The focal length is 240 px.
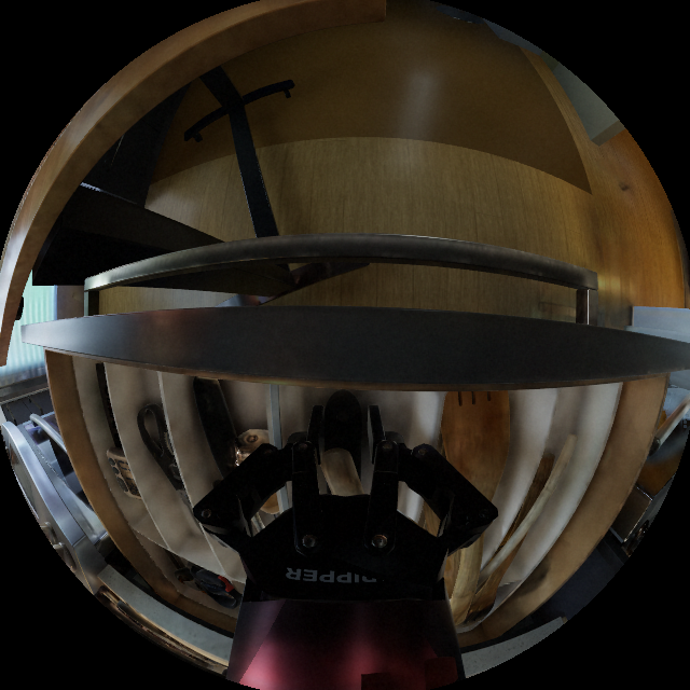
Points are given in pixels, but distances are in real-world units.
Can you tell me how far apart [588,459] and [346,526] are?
0.246 meters

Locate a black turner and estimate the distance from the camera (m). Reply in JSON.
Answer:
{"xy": [341, 436], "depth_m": 0.162}

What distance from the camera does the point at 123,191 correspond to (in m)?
0.696

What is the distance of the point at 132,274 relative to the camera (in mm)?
96

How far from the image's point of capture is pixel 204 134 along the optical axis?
847 mm

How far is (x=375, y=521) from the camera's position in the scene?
77mm

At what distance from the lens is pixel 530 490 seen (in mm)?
161

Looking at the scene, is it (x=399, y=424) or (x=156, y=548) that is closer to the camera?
(x=399, y=424)

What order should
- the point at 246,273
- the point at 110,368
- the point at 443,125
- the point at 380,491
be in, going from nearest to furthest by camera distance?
1. the point at 380,491
2. the point at 110,368
3. the point at 246,273
4. the point at 443,125

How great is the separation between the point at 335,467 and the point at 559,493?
0.253 m

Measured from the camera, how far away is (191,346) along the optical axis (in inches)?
2.56

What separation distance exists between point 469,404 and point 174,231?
36.3 centimetres

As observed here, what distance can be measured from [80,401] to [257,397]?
0.832 ft

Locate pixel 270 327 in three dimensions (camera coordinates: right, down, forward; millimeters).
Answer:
(-20, -5, 62)

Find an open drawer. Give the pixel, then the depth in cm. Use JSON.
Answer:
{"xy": [455, 353], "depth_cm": 5.8}

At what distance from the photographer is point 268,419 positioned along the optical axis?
0.137 m

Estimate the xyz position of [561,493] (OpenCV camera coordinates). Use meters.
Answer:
(0.234, 0.161, 0.155)

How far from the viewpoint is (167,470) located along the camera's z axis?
0.197 meters

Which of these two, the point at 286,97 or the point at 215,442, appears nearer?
the point at 215,442
